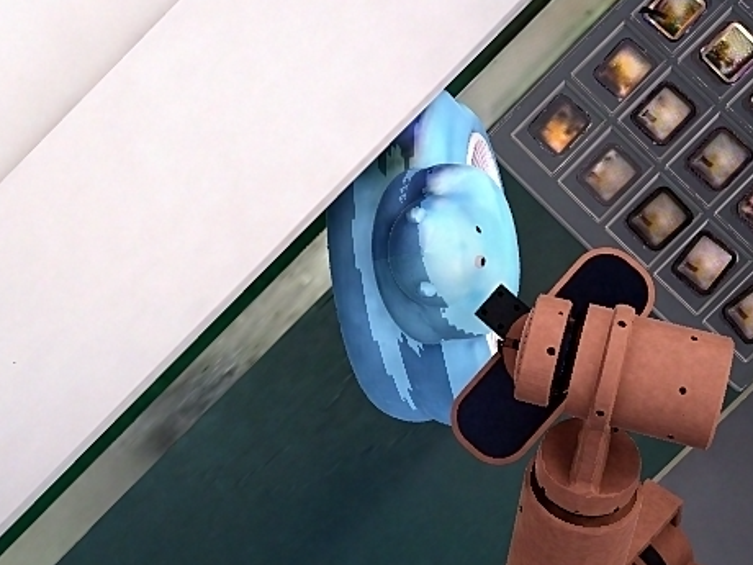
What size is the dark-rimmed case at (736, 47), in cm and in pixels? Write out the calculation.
True span ~ 4.9 cm
Endpoints: (712, 73), (752, 32)
Span in the image = sqrt((752 - 712)**2 + (73 - 32)**2) = 57 px
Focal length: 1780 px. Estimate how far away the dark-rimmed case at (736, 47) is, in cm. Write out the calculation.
Distance = focal length * true span / span in the image = 1780 * 4.9 / 57 = 153.0 cm
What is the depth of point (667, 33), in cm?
148.9
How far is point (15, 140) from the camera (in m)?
1.105
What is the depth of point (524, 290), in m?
1.506
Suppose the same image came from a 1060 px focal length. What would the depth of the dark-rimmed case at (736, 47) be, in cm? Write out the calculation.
Distance = focal length * true span / span in the image = 1060 * 4.9 / 57 = 91.1 cm
